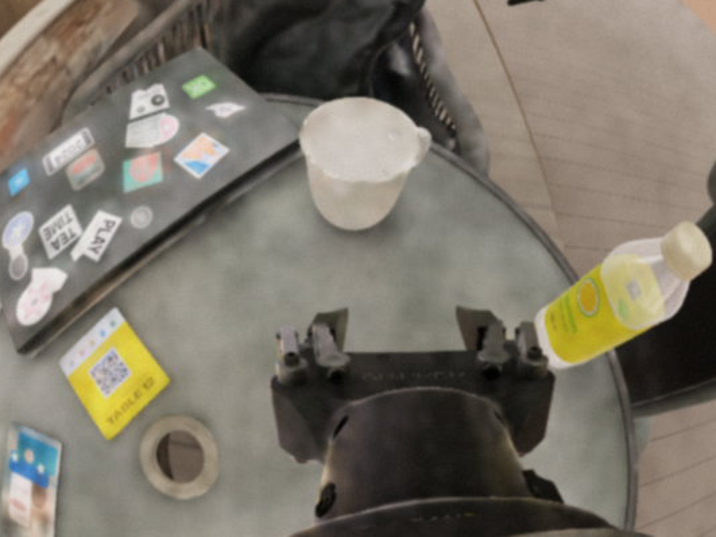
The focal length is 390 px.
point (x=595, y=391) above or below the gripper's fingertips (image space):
below
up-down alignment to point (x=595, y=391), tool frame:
11 centimetres down
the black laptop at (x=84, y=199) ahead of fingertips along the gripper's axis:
8 centimetres
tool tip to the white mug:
18 centimetres
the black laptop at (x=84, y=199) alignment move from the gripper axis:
31 centimetres left / 7 centimetres up
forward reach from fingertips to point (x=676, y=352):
15 centimetres
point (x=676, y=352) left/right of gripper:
right
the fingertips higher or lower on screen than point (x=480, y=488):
higher
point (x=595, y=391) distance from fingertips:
23 centimetres
